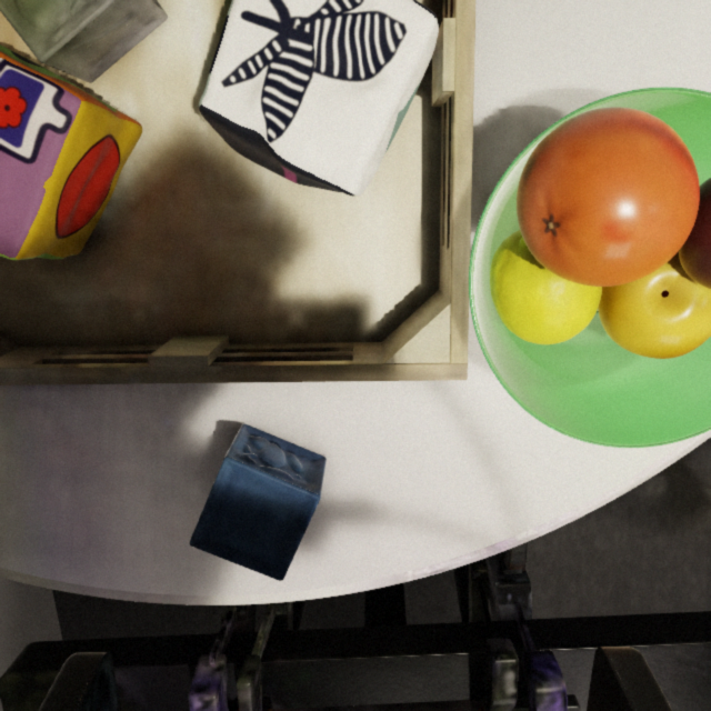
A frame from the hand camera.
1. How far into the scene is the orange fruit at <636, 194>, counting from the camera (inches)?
9.4 inches
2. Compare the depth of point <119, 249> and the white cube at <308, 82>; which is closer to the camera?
the white cube at <308, 82>
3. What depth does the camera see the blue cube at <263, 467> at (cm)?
34.2 centimetres
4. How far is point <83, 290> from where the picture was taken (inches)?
14.2 inches
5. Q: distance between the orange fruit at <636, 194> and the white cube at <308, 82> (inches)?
5.2 inches
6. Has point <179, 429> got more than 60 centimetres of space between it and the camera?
no
